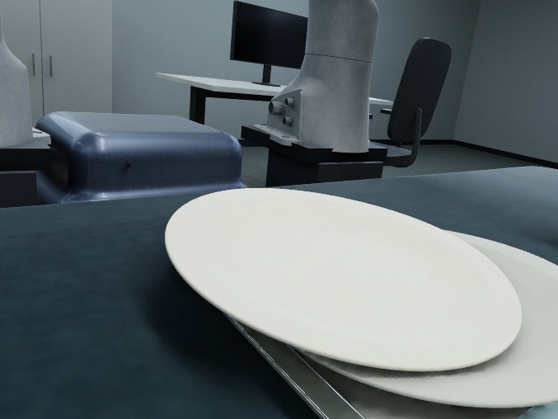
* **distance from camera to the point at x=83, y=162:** 22.0 inches
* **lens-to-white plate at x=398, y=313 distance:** 9.3 inches
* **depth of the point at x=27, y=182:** 19.4 inches
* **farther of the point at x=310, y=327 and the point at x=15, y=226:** the point at x=15, y=226
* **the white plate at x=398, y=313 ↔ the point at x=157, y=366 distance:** 4.7 inches
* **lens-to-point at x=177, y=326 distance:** 9.5 inches
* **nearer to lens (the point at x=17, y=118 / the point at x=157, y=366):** the point at x=157, y=366
